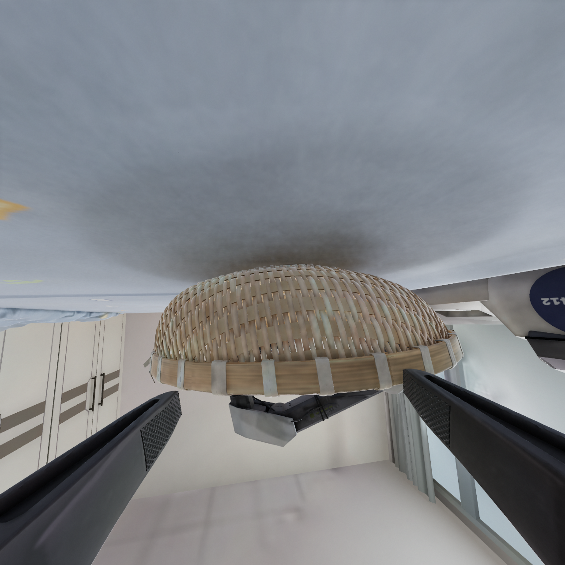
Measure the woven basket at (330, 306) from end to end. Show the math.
True size ≈ 19.4 cm
Edges: (155, 334), (445, 326)
Size in the image = √((445 − 155)² + (334 − 326)²) = 290 px
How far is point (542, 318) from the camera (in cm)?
26.2
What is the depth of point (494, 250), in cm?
18.2
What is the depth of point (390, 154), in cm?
6.7
